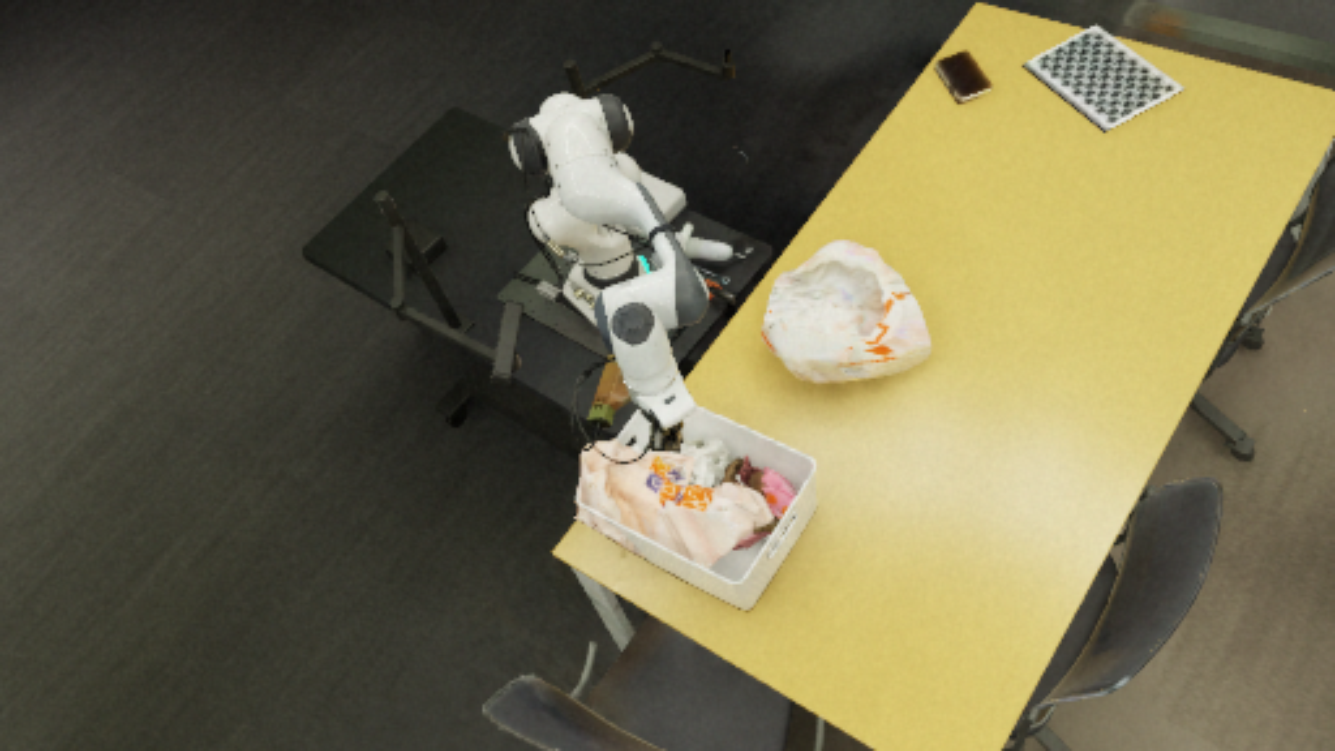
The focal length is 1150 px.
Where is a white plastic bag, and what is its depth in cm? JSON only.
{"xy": [833, 303], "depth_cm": 247.2}
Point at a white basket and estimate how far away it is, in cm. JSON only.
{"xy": [749, 585], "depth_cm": 206.5}
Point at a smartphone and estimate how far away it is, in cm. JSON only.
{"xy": [963, 89], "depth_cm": 279.9}
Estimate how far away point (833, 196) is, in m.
2.704
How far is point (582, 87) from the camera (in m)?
2.678
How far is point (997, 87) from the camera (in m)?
2.801
